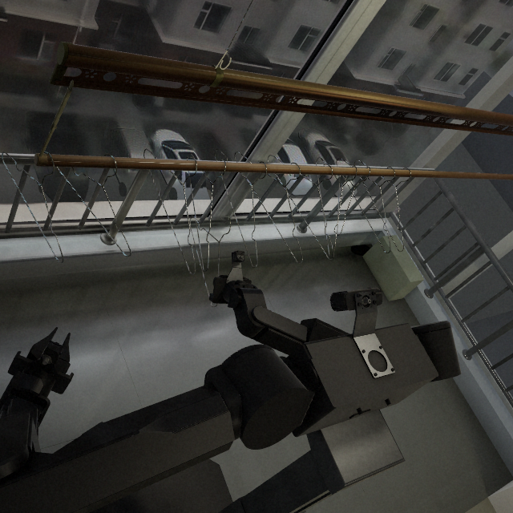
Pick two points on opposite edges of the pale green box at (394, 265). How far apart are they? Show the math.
Physical size ≈ 23.6 cm
Edges: (375, 278), (409, 256)
Size in the image = √((409 - 375)² + (278 - 256)²) = 40 px
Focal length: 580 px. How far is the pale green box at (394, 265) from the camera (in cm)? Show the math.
Distance from the camera = focal length × physical size / size in the image = 580 × 23.6 / 40 = 342.2 cm
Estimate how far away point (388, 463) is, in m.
0.998
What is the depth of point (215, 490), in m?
1.869
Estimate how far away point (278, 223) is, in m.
2.935
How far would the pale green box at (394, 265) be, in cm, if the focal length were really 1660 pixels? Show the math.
Distance from the camera = focal length × physical size / size in the image = 1660 × 23.6 / 40 = 979.4 cm
